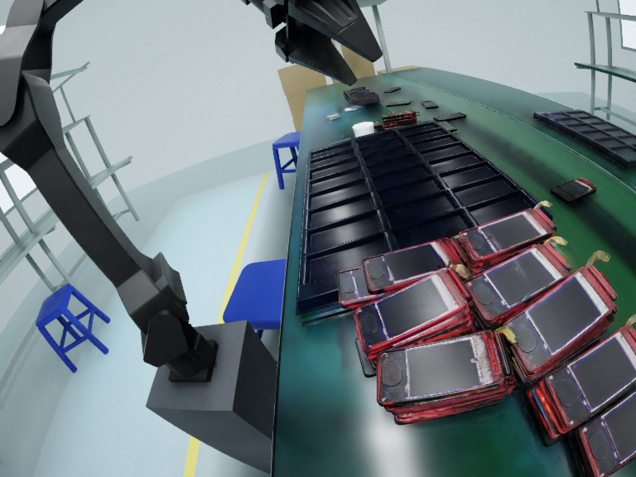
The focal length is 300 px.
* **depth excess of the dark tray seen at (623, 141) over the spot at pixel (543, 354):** 29.9 cm
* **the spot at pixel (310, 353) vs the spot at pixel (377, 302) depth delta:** 4.4 cm
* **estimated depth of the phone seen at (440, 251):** 30.8 cm
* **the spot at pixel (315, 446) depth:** 23.7 cm
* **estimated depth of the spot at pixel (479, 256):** 28.0 cm
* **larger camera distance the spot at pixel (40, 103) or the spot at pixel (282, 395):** The spot at pixel (282, 395)
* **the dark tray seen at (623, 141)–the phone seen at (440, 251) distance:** 80.4 cm
